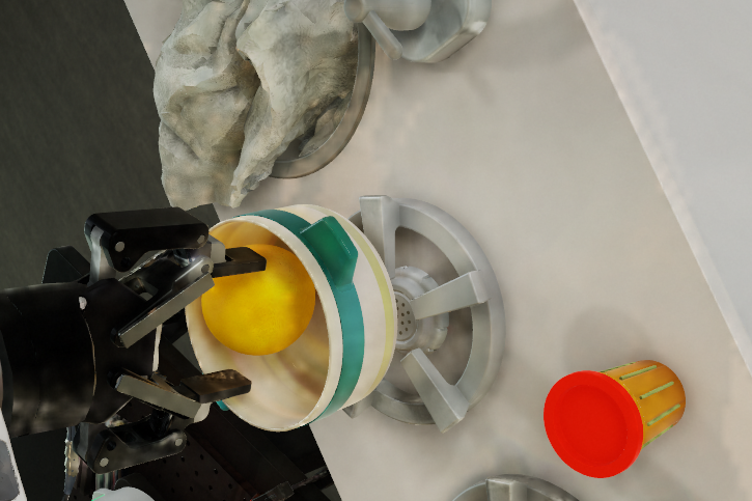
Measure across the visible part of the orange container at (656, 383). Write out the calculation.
True span ≈ 3.6 cm
Edges: (631, 362), (668, 429)
Span in the image = sqrt((668 - 631)^2 + (429 - 362)^2) = 77 px
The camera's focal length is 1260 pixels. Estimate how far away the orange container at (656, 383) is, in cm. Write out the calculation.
Distance = focal length * true span / span in the image = 1260 * 3.6 / 77 = 58.9 cm
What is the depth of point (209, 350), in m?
0.750
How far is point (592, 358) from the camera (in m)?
0.641
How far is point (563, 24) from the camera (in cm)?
60.4
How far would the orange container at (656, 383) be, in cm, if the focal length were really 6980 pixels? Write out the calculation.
Distance = focal length * true span / span in the image = 6980 * 3.6 / 77 = 326.3 cm
